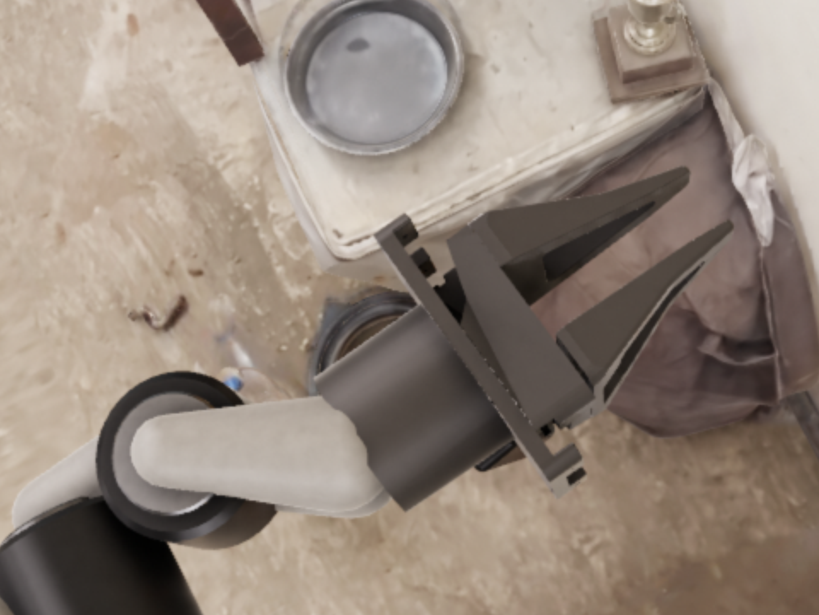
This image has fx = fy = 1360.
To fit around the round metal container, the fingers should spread 16.2 cm.
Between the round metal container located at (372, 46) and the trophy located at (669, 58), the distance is 27.0 cm.
